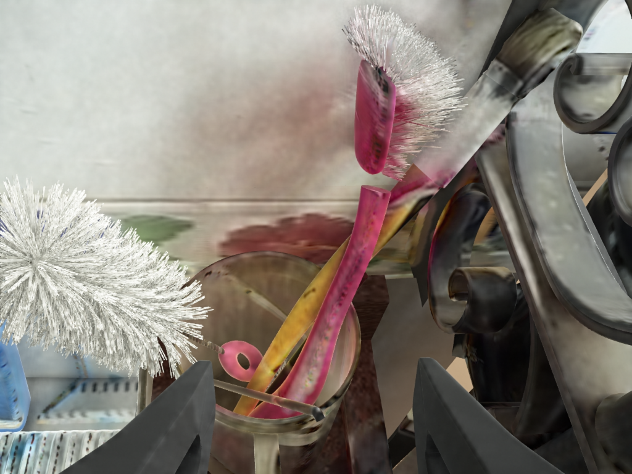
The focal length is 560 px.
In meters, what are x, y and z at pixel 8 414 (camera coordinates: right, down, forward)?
(-0.180, 0.104, 0.327)

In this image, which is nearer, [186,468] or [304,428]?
[186,468]

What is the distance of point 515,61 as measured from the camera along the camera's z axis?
222 mm

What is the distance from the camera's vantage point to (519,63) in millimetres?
222

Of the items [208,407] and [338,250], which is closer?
[208,407]

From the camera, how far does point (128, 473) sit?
0.239 feet

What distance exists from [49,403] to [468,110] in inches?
12.25

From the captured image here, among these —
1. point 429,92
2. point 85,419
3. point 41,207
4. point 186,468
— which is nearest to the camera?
point 186,468

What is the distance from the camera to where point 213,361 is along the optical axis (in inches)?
14.59

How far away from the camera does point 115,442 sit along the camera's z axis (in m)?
0.081

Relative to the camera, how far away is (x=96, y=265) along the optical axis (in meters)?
0.173

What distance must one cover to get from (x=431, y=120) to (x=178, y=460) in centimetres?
17.7

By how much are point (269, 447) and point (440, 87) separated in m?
0.167

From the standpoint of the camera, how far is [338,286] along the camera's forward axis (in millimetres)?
261

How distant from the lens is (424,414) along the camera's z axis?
0.104 meters

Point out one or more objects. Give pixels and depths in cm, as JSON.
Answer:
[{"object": "white bottle brush", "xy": [126, 316], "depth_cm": 21.3}, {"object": "pink long dish brush", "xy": [385, 122], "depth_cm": 21.8}]

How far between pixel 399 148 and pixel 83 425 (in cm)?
26.8

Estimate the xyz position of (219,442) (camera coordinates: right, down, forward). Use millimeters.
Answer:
(-49, 105, 285)
